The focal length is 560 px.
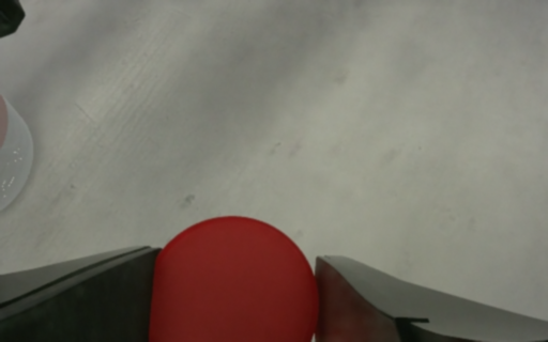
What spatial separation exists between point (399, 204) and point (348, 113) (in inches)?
1.93

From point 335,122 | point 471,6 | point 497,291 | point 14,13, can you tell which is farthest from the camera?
point 471,6

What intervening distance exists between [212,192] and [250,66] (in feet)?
0.217

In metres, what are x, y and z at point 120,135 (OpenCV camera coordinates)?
(-0.071, -0.017, 0.259)

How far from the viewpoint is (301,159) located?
254mm

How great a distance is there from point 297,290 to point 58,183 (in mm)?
185

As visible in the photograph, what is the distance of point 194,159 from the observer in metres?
0.254

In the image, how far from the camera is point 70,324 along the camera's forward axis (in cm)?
5.9

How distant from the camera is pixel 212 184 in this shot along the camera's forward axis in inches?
9.85

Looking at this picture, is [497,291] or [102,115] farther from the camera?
[102,115]

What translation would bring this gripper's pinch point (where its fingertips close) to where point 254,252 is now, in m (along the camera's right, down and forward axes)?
(0.004, 0.002, -0.001)

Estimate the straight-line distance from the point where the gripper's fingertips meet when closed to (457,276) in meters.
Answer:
0.162

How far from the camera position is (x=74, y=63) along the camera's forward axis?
27.2 cm

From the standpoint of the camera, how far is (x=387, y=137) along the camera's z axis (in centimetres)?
25.8

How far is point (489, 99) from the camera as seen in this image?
0.264 meters

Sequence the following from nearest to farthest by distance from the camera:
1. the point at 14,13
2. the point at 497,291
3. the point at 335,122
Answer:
1. the point at 14,13
2. the point at 497,291
3. the point at 335,122

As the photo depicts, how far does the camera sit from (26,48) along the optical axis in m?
0.276

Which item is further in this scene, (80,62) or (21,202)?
(80,62)

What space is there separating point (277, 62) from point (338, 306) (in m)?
0.212

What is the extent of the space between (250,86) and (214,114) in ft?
0.074

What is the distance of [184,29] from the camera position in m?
0.279

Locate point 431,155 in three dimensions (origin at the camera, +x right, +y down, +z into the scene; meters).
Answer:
(0.072, -0.007, 0.254)

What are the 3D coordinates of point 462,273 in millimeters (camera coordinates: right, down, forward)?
(79, 43, 235)

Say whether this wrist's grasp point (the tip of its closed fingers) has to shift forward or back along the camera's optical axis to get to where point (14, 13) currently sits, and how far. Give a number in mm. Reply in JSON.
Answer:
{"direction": "forward", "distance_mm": 20}

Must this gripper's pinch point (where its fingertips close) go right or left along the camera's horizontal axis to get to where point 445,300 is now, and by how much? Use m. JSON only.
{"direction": "right", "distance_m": 0.024}

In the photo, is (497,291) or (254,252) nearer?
(254,252)

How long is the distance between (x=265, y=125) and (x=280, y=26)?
5.5 centimetres
